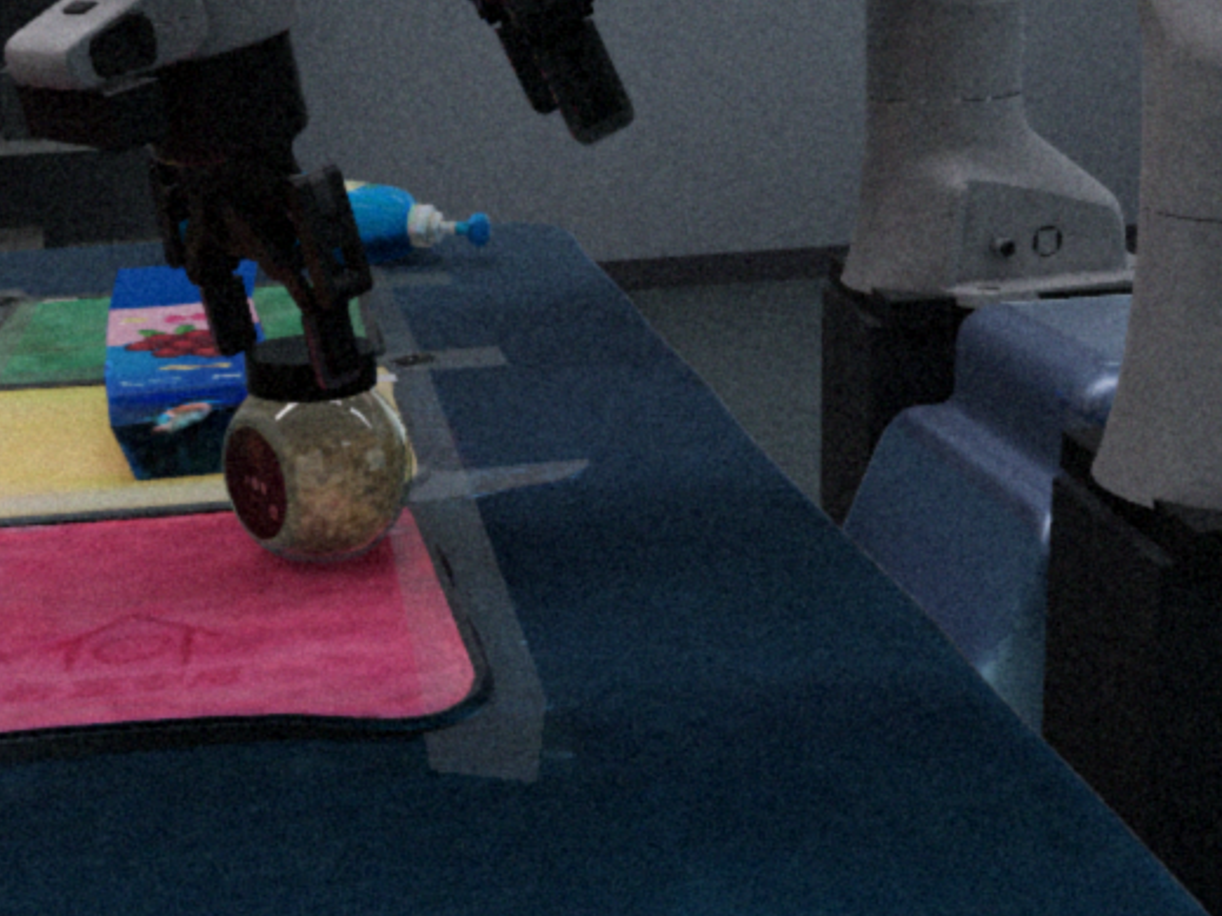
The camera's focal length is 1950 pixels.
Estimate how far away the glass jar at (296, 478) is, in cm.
98.5
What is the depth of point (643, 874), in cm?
65.7
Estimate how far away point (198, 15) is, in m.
0.84
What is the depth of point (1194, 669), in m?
0.93
